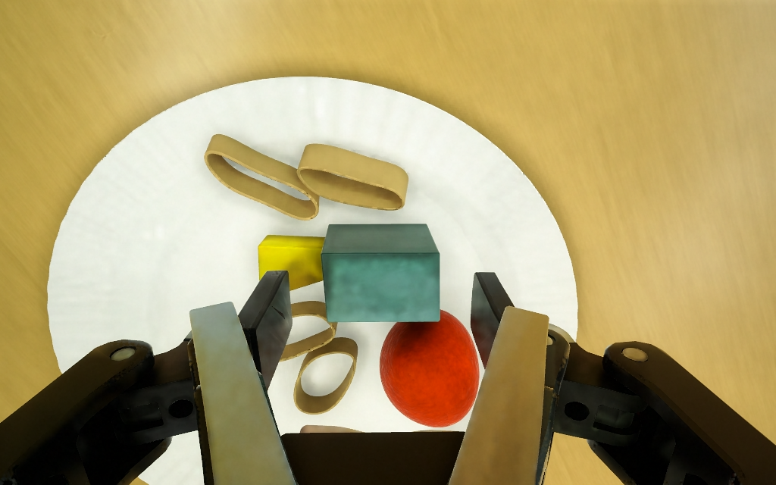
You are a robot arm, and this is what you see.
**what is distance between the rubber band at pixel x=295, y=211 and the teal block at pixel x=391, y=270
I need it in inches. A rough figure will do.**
Approximately 2 in.

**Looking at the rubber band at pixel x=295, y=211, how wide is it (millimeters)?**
Close to 18 mm.

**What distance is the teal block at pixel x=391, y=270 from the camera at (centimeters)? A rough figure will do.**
It's roughly 15 cm from the lens.

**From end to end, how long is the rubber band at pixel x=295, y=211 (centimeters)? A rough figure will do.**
4 cm end to end.

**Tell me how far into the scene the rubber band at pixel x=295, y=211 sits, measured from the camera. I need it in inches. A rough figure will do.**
The rubber band at pixel x=295, y=211 sits about 7 in away.

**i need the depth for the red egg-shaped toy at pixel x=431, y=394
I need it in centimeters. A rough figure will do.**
Depth: 16 cm.

